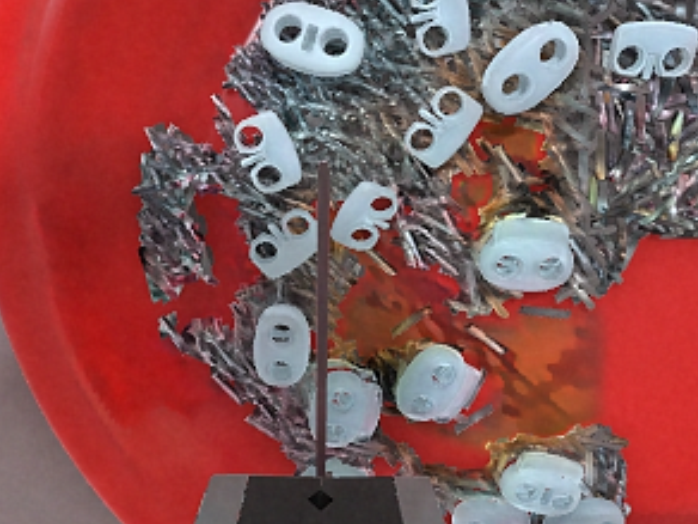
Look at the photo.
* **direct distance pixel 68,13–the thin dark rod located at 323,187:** 2.9 inches
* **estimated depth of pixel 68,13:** 4.0 inches
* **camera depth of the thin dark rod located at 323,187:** 2.4 inches
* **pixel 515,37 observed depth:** 5.0 inches
